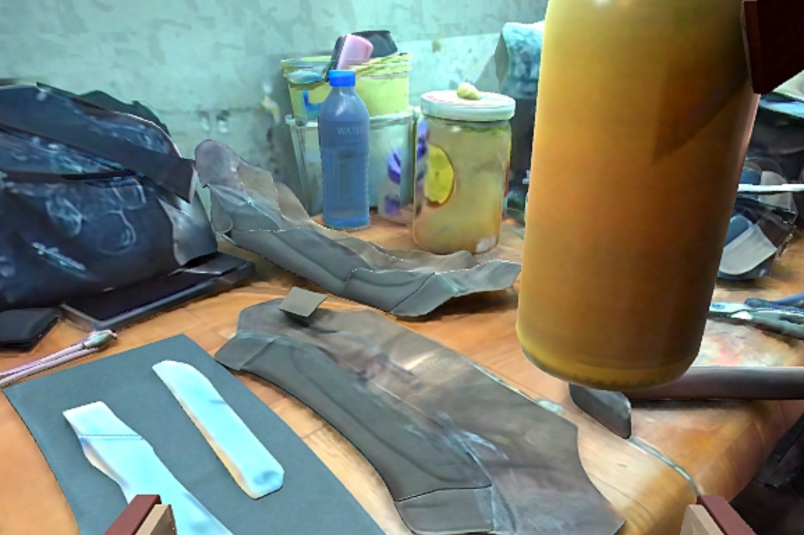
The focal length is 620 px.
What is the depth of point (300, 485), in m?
0.38
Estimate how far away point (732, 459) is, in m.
0.43
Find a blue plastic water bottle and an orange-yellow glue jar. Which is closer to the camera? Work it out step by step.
Blue plastic water bottle: at (346, 185), depth ≈ 75.5 cm
Orange-yellow glue jar: at (609, 78), depth ≈ 15.9 cm
Comparison: 15.9 < 75.5
Closer: orange-yellow glue jar
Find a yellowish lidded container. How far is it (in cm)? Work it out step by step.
Location: (443, 185)
Edges: (414, 181), (504, 188)
Size in the image = √((504 - 414)² + (188 - 181)²) = 90 px
Physical size ≈ 10.2 cm
Depth = focal length · physical size / size in the image = 620 · 10.2 / 90 = 70.3 cm
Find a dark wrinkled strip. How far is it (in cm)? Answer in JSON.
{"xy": [254, 215], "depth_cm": 64.9}
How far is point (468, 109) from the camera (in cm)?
62.5
